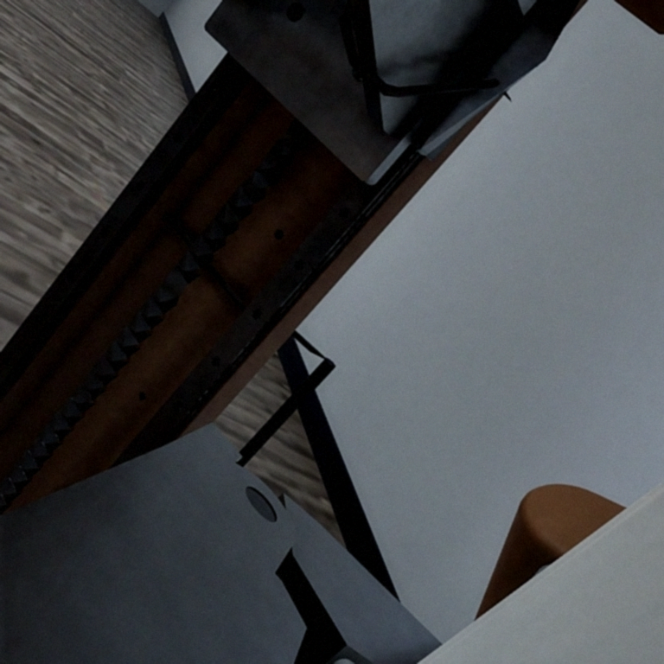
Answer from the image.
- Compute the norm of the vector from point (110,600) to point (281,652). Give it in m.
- Around 0.019 metres, point to point.
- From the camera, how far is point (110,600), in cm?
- 5.0 centimetres or so.
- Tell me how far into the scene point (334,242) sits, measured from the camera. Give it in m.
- Somewhere near 0.430 metres.
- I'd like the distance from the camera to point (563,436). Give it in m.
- Approximately 1.752 metres.
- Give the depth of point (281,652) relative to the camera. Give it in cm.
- Maybe 6.3 centimetres.
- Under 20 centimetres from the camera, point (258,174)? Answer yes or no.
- no
